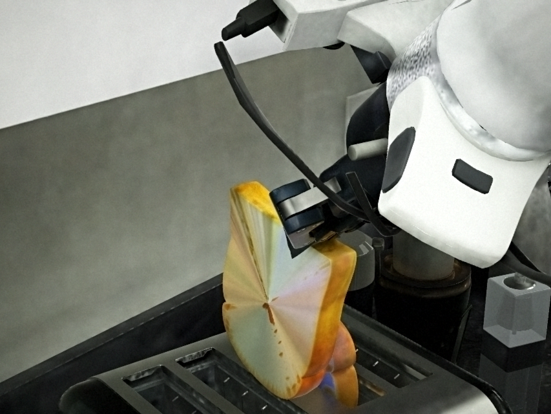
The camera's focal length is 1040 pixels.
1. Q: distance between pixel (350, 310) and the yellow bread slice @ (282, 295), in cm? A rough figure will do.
22cm
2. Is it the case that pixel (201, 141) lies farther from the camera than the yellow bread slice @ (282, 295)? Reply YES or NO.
YES
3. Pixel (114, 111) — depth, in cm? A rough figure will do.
Approximately 99cm.
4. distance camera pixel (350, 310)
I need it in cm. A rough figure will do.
91cm or so.
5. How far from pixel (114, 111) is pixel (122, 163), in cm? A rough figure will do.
The distance is about 5cm.
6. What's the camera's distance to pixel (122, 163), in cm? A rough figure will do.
Estimated at 101cm.
